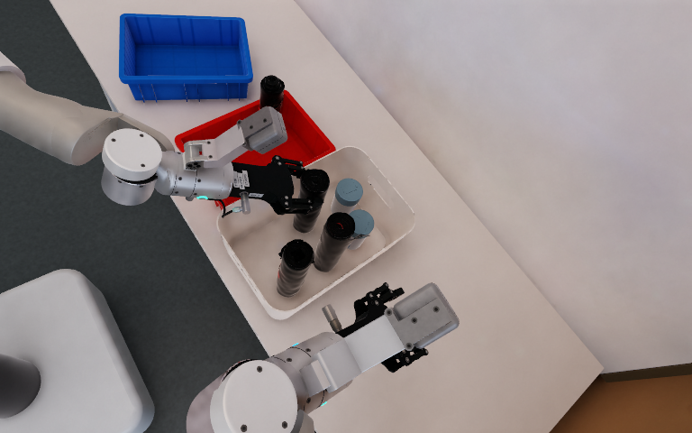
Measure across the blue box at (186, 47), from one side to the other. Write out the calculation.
Physical size: about 18.1 cm
Opposite edges: (186, 15), (186, 100)
Size in the image = 100 - 15 = 85 px
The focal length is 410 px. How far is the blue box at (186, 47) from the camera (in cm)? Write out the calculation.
Distance = focal length * physical size / size in the image = 410 * 18.1 / 85 = 87.3 cm
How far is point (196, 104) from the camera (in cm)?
84.3
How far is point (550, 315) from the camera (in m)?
0.803
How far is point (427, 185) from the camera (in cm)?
87.8
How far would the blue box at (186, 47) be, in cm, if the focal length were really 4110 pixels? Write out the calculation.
Distance = focal length * physical size / size in the image = 4110 * 18.1 / 85 = 875.2 cm
